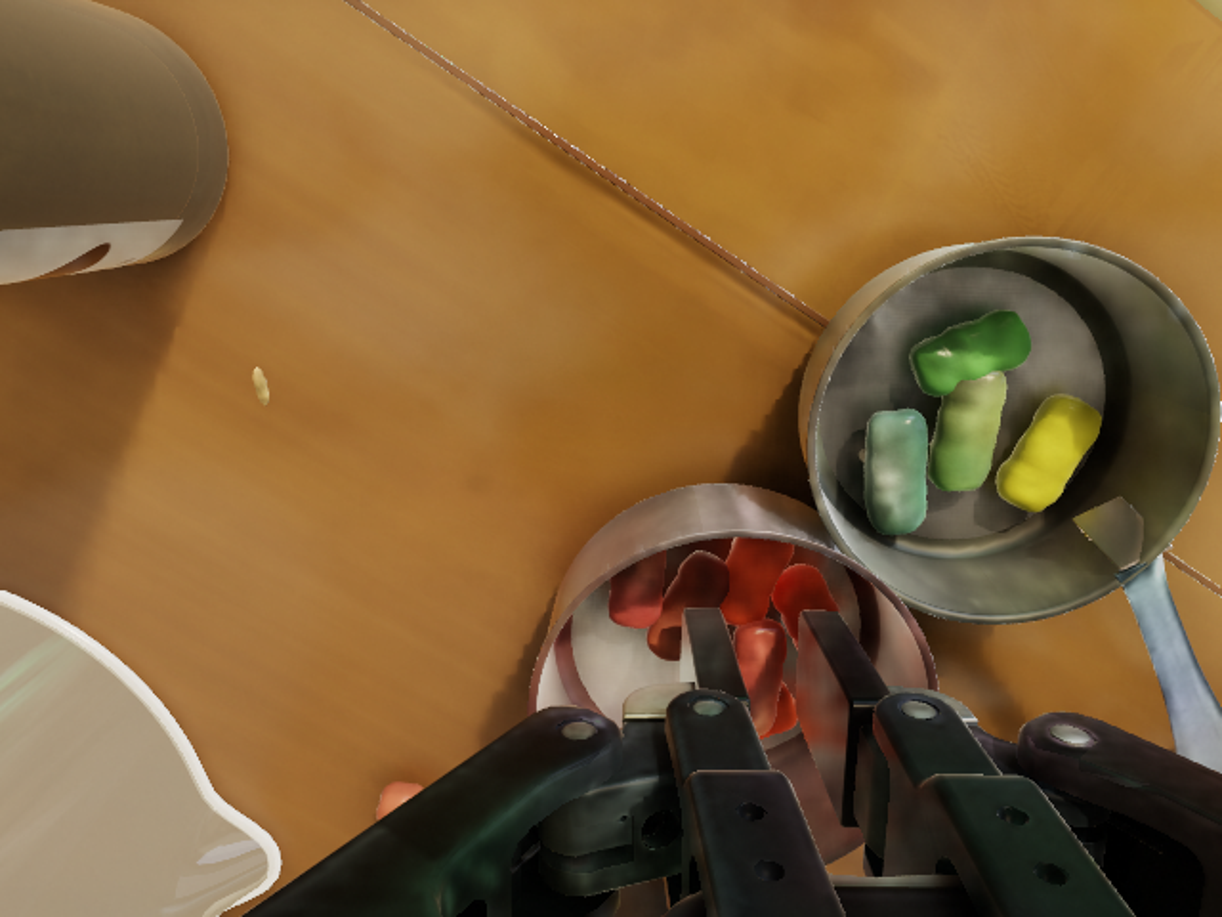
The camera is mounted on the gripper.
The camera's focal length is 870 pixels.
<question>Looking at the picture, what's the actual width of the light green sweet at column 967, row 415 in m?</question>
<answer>0.011 m</answer>
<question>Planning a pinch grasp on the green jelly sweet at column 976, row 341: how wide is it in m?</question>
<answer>0.010 m</answer>
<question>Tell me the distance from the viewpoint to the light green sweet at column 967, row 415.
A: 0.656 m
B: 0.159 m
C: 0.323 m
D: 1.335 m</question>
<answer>B</answer>
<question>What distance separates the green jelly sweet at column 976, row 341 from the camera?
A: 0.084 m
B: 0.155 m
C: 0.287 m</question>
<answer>B</answer>
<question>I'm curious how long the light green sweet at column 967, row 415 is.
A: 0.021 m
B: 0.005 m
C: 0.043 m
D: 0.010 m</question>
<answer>A</answer>
